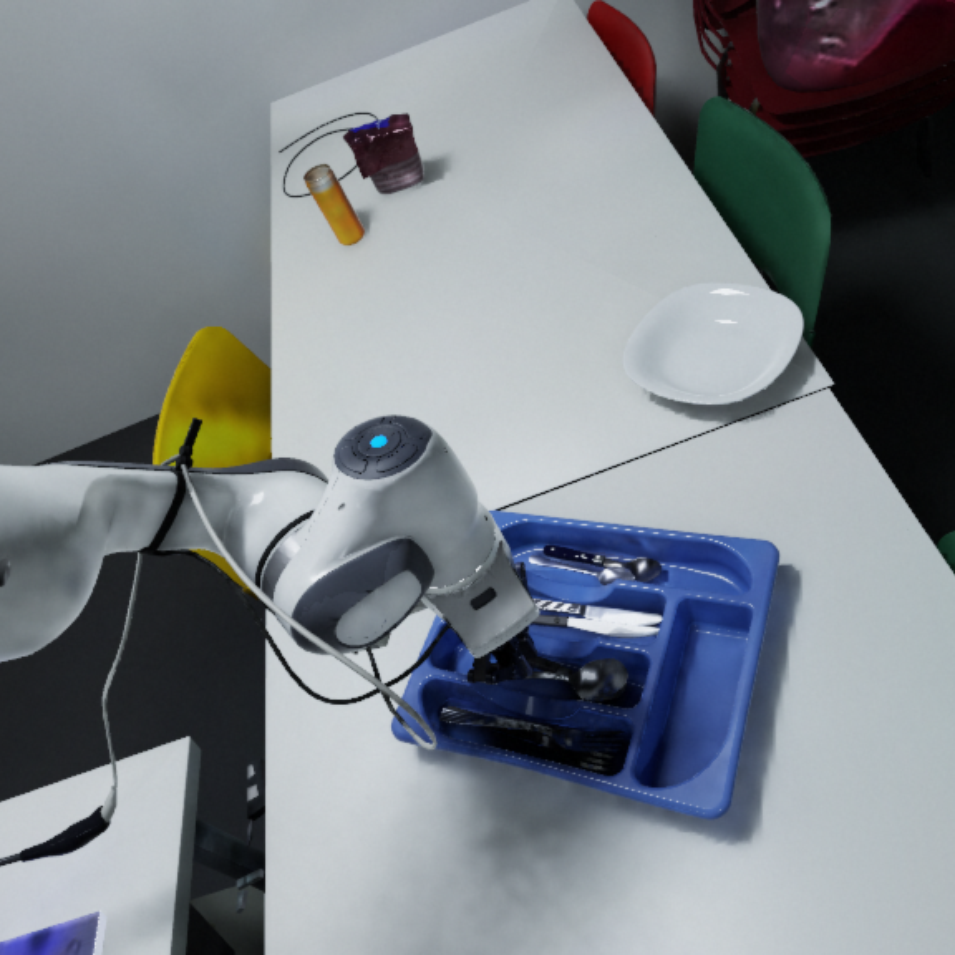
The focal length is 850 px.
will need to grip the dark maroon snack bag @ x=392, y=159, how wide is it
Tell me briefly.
Something like 11.8 cm.

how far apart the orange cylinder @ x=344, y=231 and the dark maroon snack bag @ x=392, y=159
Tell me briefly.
It comes to 15.5 cm.

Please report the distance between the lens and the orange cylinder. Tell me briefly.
The orange cylinder sits about 153.1 cm away.

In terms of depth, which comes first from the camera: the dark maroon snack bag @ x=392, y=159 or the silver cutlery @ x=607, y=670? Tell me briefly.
The silver cutlery is in front.

